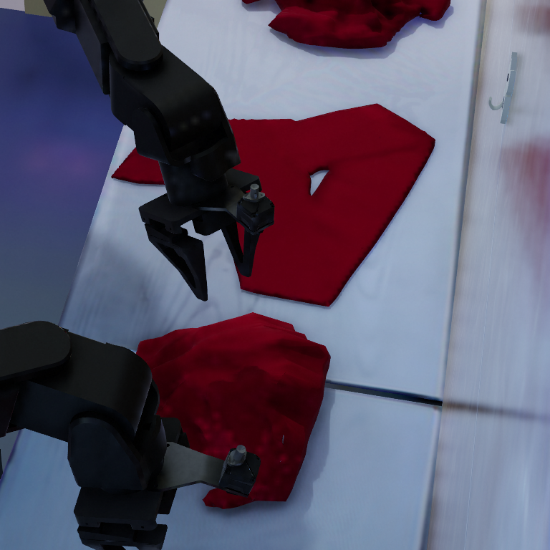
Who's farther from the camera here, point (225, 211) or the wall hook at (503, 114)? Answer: point (225, 211)
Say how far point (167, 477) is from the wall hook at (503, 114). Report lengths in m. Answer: approximately 0.39 m
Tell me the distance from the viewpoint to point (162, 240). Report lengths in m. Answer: approximately 1.52 m
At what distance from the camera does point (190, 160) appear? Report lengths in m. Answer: approximately 1.48 m
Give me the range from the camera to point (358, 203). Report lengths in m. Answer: approximately 1.84 m
